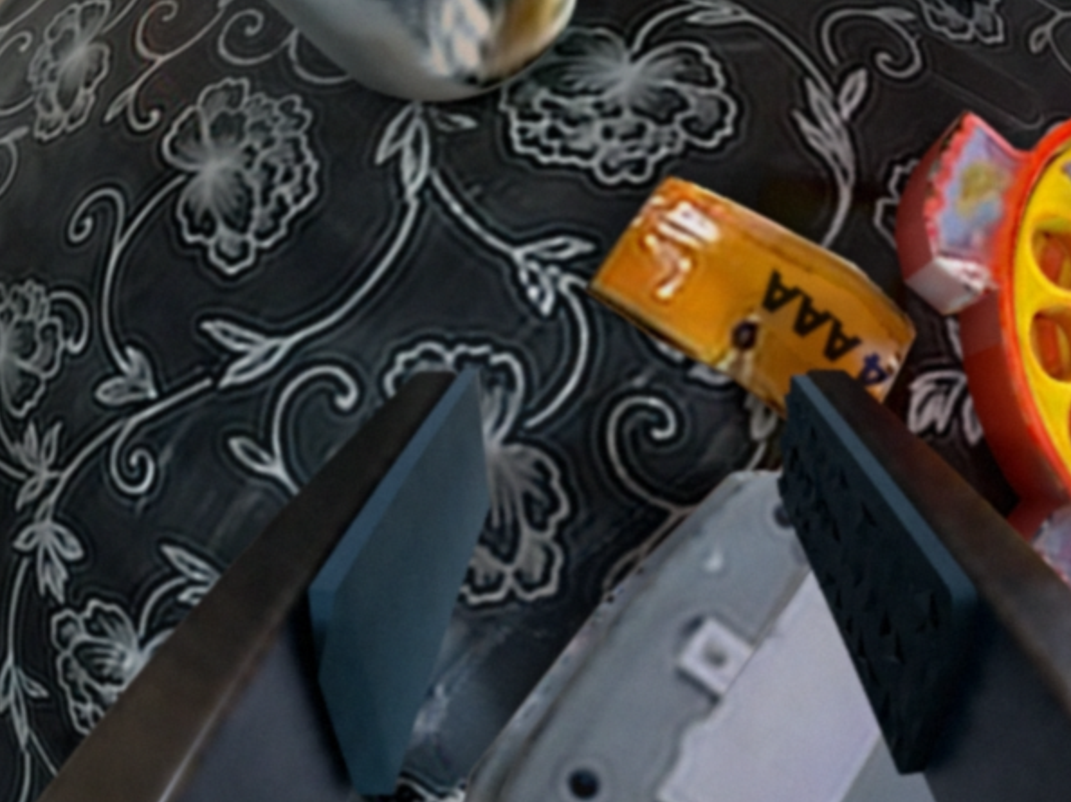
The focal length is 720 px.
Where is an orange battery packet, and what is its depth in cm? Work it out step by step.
Pixel: (698, 303)
Endpoints: (629, 224), (890, 386)
Span in the image = √((890 - 629)² + (386 - 224)²) = 307 px
Real span ≈ 8.3 cm
Distance from the camera = focal length · real span / span in the image = 720 · 8.3 / 307 = 19.5 cm
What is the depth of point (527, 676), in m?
0.181
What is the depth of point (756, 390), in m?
0.188
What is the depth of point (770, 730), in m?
0.128
